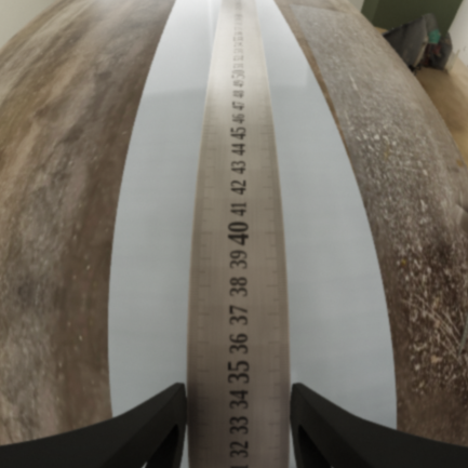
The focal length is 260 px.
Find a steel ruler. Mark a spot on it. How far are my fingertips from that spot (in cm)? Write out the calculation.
Where the fingertips would meet: at (238, 398), depth ~ 7.2 cm
Steel ruler: at (238, 242), depth ~ 9.6 cm
Forward = object depth - fingertip depth = 9.6 - 7.2 = 2.4 cm
Right of the fingertips ~ 0.0 cm
Down from the fingertips ~ -5.1 cm
Straight-line distance = sqrt(forward**2 + right**2 + down**2) = sqrt(2.4**2 + 0.0**2 + (-5.1)**2) = 5.6 cm
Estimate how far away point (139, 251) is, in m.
0.17
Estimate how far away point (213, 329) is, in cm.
8.3
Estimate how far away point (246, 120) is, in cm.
12.2
